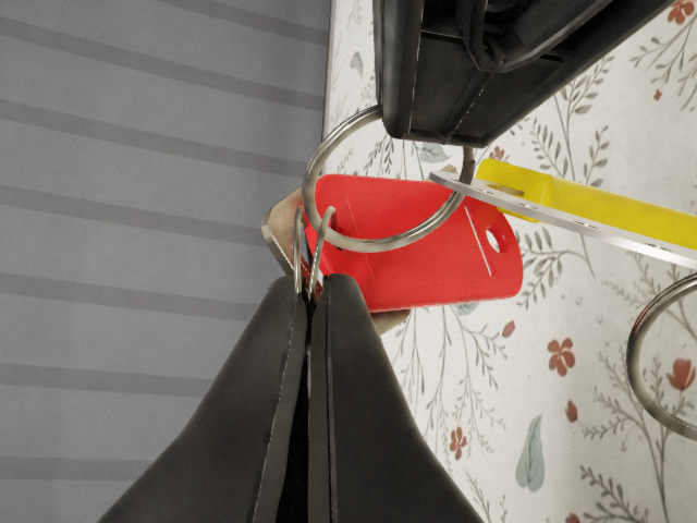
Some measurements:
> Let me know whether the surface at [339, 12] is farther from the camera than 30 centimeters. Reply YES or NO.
YES.
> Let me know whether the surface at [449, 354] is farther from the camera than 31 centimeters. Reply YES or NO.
YES.
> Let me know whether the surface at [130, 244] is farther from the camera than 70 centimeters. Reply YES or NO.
NO.
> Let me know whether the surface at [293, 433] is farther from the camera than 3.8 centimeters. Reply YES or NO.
YES.
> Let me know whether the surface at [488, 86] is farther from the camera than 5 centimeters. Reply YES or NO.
YES.
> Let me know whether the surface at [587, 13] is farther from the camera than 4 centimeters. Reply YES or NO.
YES.
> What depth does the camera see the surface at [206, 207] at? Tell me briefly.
Roughly 57.1 centimeters.
